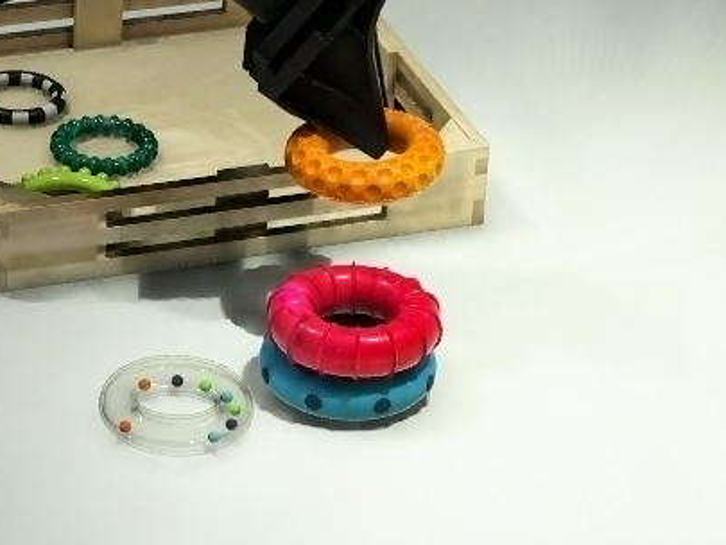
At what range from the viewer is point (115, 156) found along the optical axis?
272.3cm

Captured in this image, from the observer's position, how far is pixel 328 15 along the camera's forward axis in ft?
8.204

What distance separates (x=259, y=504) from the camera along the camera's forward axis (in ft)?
7.887

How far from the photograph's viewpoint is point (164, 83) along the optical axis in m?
2.808

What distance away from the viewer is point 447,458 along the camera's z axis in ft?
8.055

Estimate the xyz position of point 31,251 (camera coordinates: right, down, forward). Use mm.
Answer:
(-187, -12, 2573)

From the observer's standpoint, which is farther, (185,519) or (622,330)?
(622,330)

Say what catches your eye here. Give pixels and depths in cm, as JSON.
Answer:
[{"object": "orange ring", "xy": [312, 164], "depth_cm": 250.5}, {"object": "dark green ring", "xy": [60, 140], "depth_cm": 271.3}, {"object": "transparent ring", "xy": [208, 388], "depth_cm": 247.3}, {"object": "red ring", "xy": [357, 289], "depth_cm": 251.2}]

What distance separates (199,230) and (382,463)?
0.230 m

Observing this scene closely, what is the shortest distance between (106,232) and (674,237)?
13.50 inches

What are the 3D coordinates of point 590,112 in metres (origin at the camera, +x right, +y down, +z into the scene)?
(0.141, -0.099, 2.813)

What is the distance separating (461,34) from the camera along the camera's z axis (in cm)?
289.5

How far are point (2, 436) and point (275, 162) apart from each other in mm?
350

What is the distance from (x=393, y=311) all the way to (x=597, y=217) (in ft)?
0.786

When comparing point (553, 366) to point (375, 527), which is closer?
point (375, 527)

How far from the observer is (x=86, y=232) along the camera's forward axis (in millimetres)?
2580

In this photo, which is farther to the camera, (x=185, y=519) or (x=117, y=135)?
(x=117, y=135)

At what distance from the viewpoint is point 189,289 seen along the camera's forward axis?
8.516 feet
